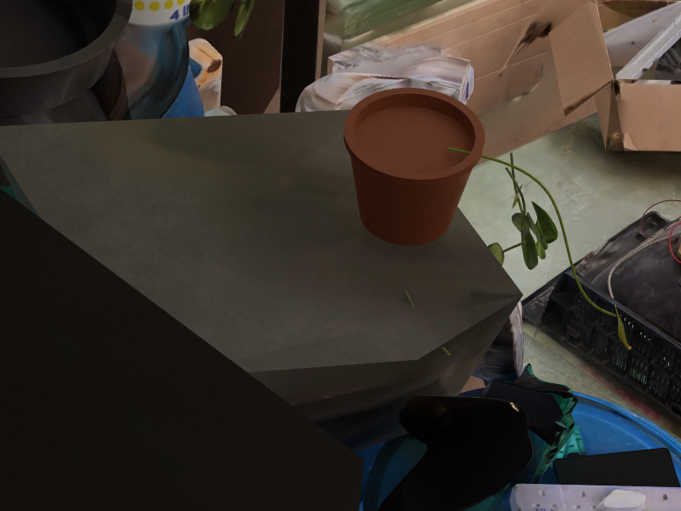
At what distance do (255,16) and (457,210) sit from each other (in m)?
1.647

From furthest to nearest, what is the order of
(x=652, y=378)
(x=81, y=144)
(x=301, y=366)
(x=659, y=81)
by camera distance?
(x=659, y=81) → (x=652, y=378) → (x=81, y=144) → (x=301, y=366)

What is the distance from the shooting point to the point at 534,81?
4983 millimetres

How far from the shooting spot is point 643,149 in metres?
4.592

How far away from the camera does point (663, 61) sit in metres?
4.719

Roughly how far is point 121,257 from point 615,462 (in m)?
0.718

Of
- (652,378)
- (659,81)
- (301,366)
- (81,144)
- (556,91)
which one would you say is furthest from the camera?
(556,91)

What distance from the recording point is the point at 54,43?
440.1 cm

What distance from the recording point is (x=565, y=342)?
14.191ft

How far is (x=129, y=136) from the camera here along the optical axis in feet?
12.866

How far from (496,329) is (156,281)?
1.475ft

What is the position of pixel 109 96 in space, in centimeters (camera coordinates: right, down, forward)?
(-34.0, -23.5, 433.0)

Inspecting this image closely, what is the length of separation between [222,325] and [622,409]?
0.648 metres

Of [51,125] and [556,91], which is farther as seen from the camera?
[556,91]

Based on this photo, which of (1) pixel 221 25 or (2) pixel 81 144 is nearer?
(2) pixel 81 144

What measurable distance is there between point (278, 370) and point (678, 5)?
4.630 feet

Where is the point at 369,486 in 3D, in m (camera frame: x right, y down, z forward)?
(0.038, 0.303, 3.855)

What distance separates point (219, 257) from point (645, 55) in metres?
1.204

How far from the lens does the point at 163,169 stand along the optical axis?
152.65 inches

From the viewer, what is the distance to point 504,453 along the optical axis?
3775mm

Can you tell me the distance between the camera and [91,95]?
4296 mm

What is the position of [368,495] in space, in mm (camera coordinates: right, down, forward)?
(37, 314, 3844)
